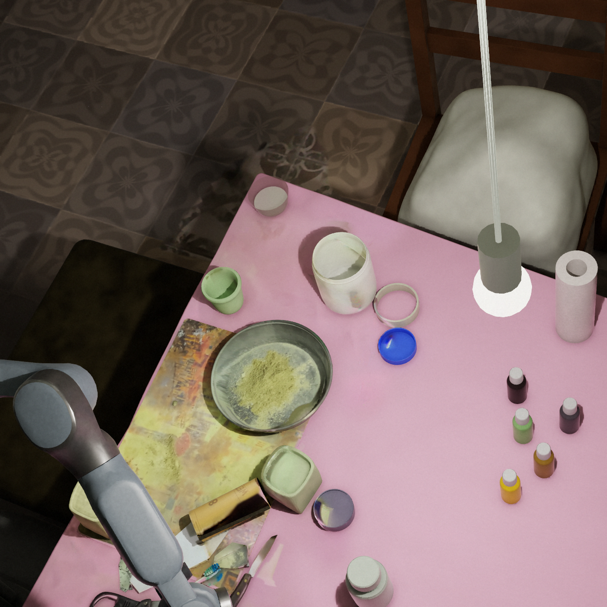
Range to the yellow sandpaper roll located at x=222, y=517? Round it. Spell it out.
Answer:
Two hundred centimetres.
Depth estimate for the grey metal bowl located at x=272, y=397, please. Round it. Spell it out.
Answer:
Two hundred fourteen centimetres.
Work out how far the pale green container located at x=287, y=466 is from the camera's viewpoint. Round it. Spell it out.
Answer:
One hundred ninety-nine centimetres.
please estimate depth for point x=170, y=580
Round it. Spell it out.
Answer:
One hundred sixty centimetres.
What distance is the clear cup located at x=265, y=188 from the camera at? Round it. Spell it out.
Answer:
Two hundred thirty-seven centimetres.
Which one is deeper in the image, the white cylindrical container located at x=346, y=267 or point x=467, y=88?
Answer:
Point x=467, y=88.
Is point x=53, y=213 further away from the camera than point x=193, y=473? Write 1 for yes and 0 for no.
Answer:
1
At what distance from the camera does point x=539, y=116 appear? Round it. Spell it out.
Answer:
Two hundred thirty-two centimetres.
